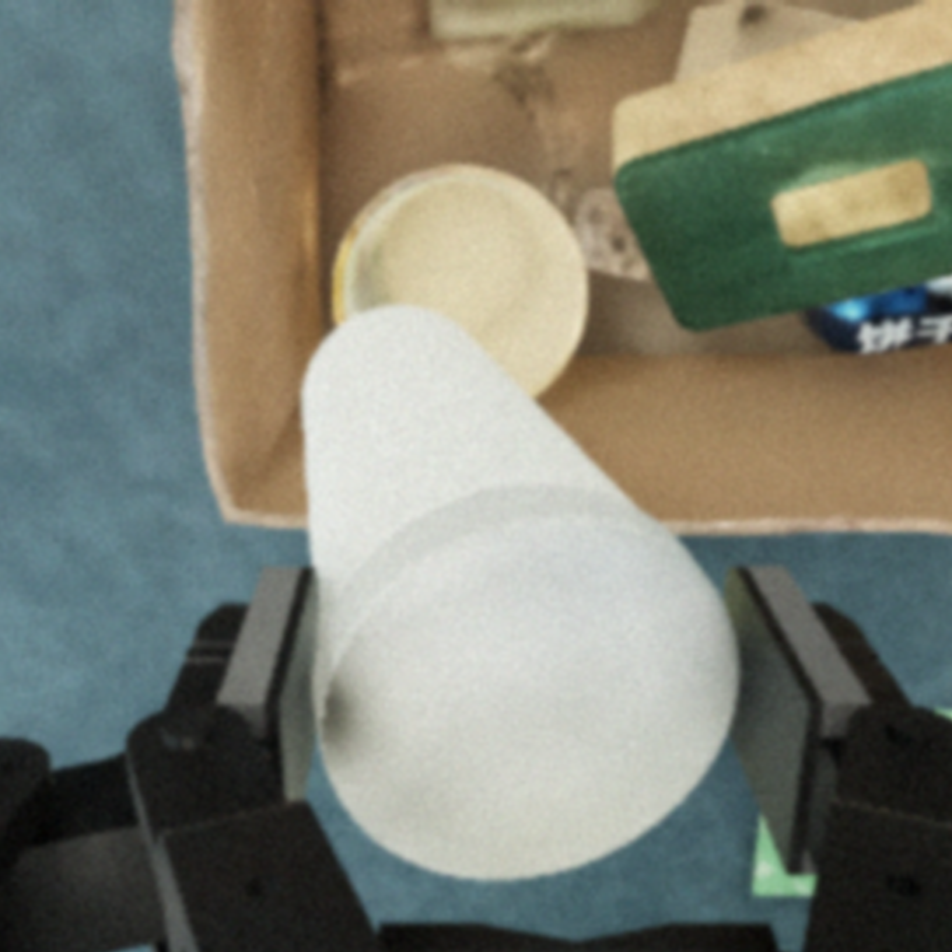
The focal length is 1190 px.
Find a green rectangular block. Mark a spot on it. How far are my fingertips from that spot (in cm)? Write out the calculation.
Where the fingertips would meet: pixel (521, 640), depth ≈ 15.9 cm
Green rectangular block: pixel (740, 152), depth ≈ 30.1 cm
Forward = object depth - fingertip depth = 30.1 - 15.9 = 14.2 cm
Right of the fingertips ≈ 6.4 cm
Down from the fingertips ≈ -10.7 cm
Distance = √(forward² + right² + down²) = √(14.2² + 6.4² + (-10.7)²) = 18.9 cm
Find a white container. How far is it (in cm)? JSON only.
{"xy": [460, 432], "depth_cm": 16.7}
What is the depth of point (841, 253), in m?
0.330
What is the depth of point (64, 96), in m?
0.397
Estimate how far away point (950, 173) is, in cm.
30.2
